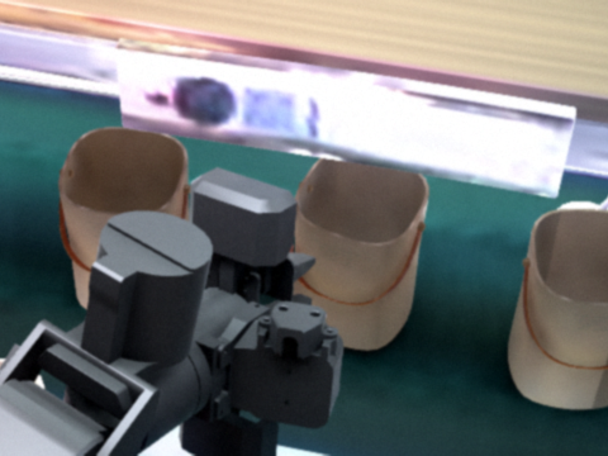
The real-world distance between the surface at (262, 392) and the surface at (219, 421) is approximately 71 mm.
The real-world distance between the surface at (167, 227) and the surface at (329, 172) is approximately 498 mm.
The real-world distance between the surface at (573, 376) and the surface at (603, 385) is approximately 30 mm.
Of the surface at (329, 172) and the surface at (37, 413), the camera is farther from the surface at (329, 172).
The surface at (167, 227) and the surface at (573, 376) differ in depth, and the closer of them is the surface at (167, 227).
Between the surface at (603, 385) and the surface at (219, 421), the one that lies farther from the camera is the surface at (603, 385).
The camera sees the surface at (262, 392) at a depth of 744 mm.
